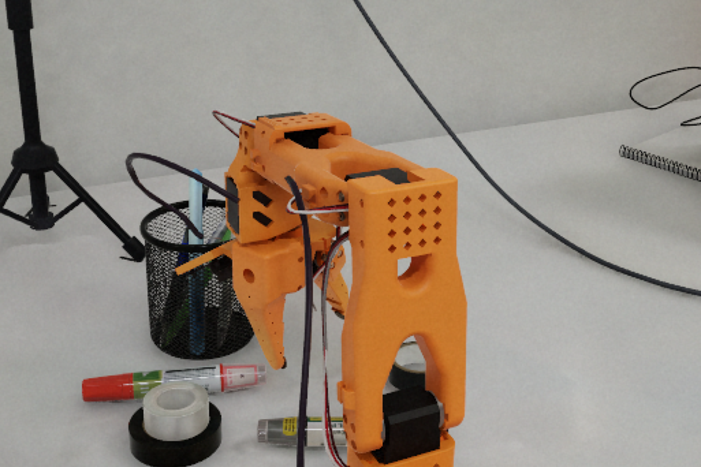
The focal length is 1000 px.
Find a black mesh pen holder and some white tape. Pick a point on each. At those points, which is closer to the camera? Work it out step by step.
Black mesh pen holder: at (235, 339), depth: about 78.4 cm
White tape: at (179, 422), depth: about 65.4 cm
Comparison: 65.4 < 78.4
Answer: white tape
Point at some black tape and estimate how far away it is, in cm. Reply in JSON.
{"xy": [155, 449], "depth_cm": 65.2}
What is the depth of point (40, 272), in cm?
90.1
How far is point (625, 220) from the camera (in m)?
1.075
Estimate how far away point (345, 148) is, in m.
0.562
